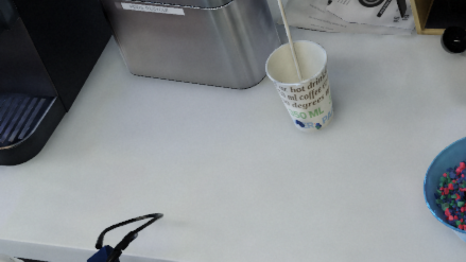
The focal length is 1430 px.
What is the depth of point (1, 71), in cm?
217.8
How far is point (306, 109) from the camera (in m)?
2.006
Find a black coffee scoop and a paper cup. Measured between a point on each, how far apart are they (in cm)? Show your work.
Black coffee scoop: at (454, 45), depth: about 209.6 cm
Paper cup: at (314, 88), depth: about 197.9 cm
Offset across the image: about 21.8 cm
Depth offset = 209.6 - 197.9 = 11.7 cm
Total distance = sqrt(offset across the image^2 + depth offset^2) = sqrt(21.8^2 + 11.7^2) = 24.7 cm
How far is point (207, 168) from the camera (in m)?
2.048
